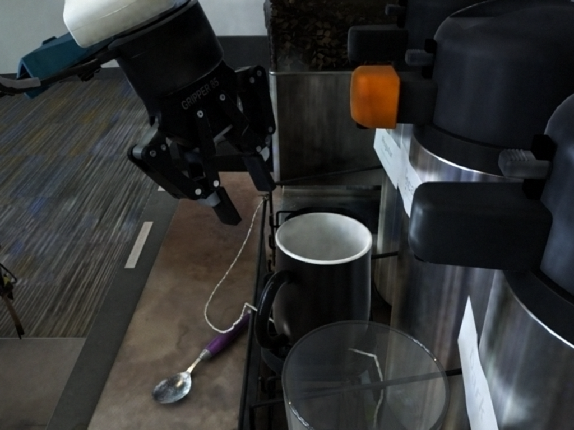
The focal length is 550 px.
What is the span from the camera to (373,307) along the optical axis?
704 mm

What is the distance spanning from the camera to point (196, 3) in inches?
15.43

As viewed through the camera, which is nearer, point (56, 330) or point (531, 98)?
point (531, 98)

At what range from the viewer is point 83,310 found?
200.4 centimetres

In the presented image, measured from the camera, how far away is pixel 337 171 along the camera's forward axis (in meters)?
0.730

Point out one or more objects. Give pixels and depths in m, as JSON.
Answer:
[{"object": "string", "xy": [218, 330], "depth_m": 0.643}, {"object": "purple handled spoon", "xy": [177, 382], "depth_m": 0.598}, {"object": "black rack", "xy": [253, 347], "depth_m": 0.557}, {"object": "drip tray", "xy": [314, 209], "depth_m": 0.699}, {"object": "black mug", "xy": [324, 242], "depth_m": 0.512}]

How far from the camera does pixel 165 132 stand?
16.26 inches

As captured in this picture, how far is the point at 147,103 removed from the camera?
1.341 ft

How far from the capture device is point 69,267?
223.0 cm

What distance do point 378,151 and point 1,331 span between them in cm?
175.4

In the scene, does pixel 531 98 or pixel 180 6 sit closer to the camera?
pixel 531 98

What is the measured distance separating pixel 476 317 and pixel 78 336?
5.700 ft

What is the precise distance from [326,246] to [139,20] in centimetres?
27.0

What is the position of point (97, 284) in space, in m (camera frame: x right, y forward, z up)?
(-0.735, 2.137, -0.269)

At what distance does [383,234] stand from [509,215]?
41.6 centimetres

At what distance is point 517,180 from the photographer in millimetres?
353

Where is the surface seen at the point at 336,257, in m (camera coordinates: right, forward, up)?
(0.046, 0.519, -0.040)

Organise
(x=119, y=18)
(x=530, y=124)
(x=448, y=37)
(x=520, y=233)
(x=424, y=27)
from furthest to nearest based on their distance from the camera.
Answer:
(x=424, y=27), (x=448, y=37), (x=530, y=124), (x=119, y=18), (x=520, y=233)
